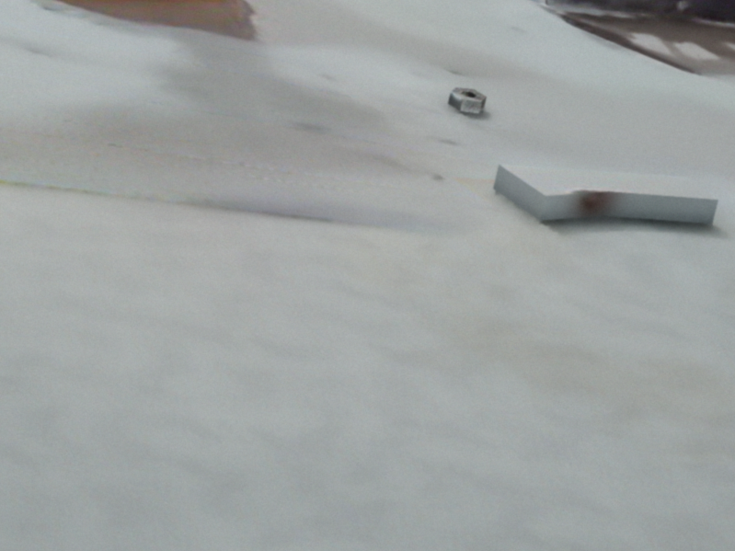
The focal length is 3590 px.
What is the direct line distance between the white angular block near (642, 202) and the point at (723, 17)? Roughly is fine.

1 foot

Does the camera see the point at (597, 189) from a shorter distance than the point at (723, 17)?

yes

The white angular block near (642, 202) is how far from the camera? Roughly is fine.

5 feet

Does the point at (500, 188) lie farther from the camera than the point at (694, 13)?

no

